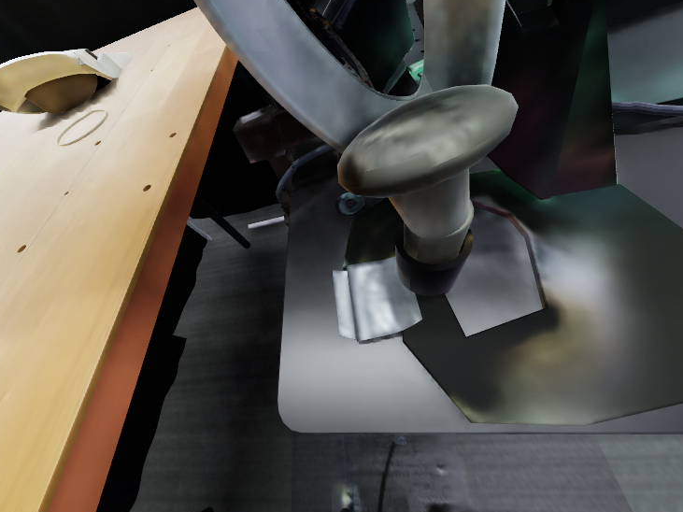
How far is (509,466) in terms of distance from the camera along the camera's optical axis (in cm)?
67.9

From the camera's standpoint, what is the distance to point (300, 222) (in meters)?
0.17

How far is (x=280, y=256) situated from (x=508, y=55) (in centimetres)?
120.5

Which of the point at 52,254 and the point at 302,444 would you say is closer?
the point at 52,254

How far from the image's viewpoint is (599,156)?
4.71 inches

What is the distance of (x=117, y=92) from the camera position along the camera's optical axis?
37.4 centimetres

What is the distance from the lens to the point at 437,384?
0.11m

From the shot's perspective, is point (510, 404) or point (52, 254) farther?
point (52, 254)

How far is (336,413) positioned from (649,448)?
1.07 meters

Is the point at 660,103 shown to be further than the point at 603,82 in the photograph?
Yes

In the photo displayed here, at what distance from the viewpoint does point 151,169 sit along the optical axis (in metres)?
0.23

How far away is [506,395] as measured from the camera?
9.7 cm

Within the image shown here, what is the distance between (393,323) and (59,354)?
0.675ft

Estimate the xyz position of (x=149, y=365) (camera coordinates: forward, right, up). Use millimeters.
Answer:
(924, -780, -444)

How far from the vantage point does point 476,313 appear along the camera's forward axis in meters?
0.12

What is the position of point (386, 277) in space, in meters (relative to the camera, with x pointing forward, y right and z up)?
(0.132, 0.025, -0.012)

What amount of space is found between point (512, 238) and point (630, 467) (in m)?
1.01
